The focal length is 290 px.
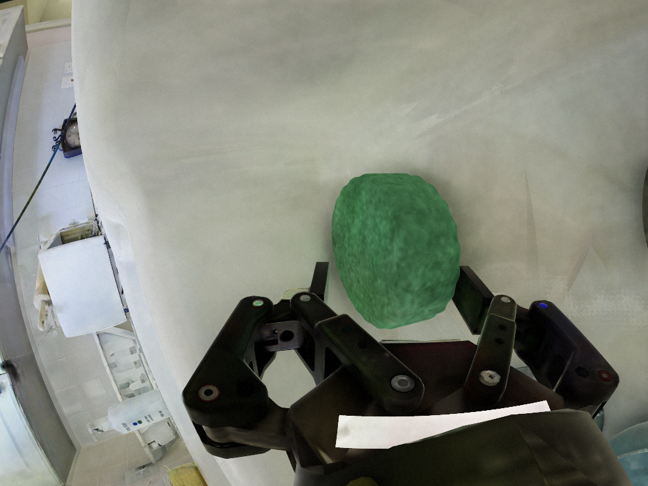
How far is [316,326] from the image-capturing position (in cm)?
9.6

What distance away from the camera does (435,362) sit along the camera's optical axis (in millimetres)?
82

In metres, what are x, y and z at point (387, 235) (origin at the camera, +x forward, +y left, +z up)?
(0.149, -0.033, 0.004)

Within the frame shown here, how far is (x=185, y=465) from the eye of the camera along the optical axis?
0.418m

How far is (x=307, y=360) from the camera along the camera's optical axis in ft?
0.366

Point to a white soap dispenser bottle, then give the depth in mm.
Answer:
(131, 412), 432 mm

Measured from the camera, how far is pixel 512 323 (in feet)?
0.285

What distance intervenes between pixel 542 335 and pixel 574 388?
0.044 meters

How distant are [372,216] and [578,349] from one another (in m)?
0.123

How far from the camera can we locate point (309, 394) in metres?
0.073

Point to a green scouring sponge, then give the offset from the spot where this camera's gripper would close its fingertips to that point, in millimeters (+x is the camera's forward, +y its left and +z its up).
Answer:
(409,227), offset (-30, -2, 26)

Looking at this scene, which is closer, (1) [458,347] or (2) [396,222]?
(1) [458,347]

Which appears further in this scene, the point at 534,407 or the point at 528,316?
the point at 528,316

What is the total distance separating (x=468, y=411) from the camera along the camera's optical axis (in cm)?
6.2

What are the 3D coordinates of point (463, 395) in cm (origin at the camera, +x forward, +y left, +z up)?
(6.7, -3.9, -4.2)

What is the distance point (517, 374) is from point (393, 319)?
83 millimetres

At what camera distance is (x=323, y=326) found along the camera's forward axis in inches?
3.62

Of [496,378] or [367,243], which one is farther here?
[367,243]
